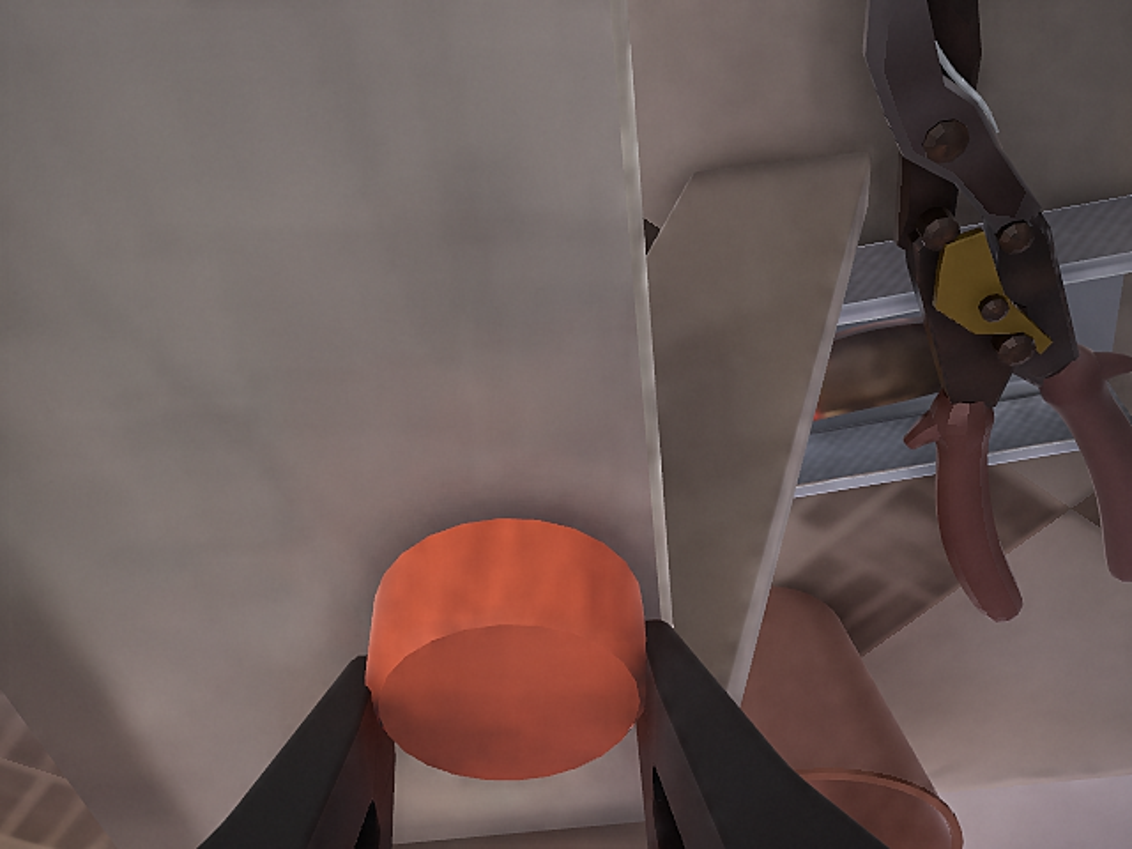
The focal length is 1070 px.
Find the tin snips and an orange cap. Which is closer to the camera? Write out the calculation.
Tin snips: at (1009, 273), depth: about 30.5 cm
Orange cap: at (508, 690), depth: about 10.3 cm
Depths: 10.3 < 30.5
Closer: orange cap
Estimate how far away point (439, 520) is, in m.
0.113
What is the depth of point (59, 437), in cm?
10.4
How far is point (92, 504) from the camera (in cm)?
11.0
